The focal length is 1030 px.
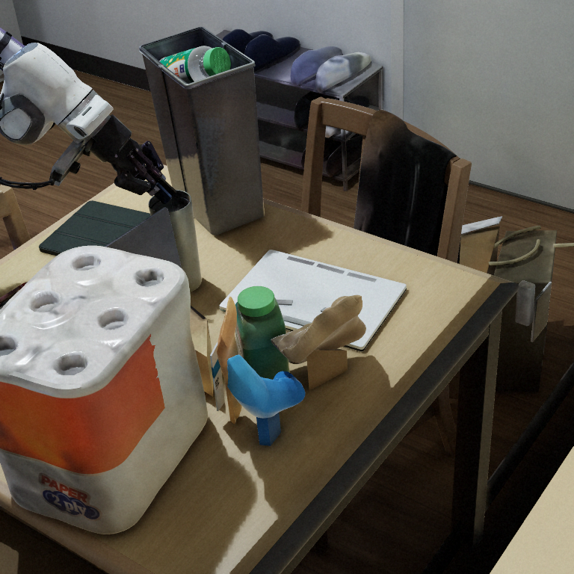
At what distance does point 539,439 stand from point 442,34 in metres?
1.44

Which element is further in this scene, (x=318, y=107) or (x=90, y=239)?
(x=318, y=107)

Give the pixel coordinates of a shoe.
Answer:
[273,50]

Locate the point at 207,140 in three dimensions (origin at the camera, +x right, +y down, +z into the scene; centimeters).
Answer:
(-15.4, -28.4, 199.0)

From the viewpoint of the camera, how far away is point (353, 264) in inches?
79.54

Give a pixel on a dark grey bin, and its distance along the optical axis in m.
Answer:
(211, 187), 2.058 m

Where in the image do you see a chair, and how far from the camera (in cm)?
[349,122], 234.7 cm

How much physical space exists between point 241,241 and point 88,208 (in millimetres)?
364

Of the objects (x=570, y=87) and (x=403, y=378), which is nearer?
(x=403, y=378)

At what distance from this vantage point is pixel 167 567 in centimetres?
147.0

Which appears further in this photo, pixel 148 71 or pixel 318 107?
pixel 318 107

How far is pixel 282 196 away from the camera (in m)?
3.65

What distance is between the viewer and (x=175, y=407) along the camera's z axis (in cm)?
156.3

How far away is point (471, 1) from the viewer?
10.669 ft

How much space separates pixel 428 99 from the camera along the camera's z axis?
355.1 cm

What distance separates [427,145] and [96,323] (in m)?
0.98

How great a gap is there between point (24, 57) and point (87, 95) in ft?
0.39

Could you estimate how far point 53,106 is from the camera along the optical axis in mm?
1743

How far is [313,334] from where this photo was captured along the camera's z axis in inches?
61.46

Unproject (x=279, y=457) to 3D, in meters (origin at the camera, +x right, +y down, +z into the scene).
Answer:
(-0.012, 0.269, 1.626)
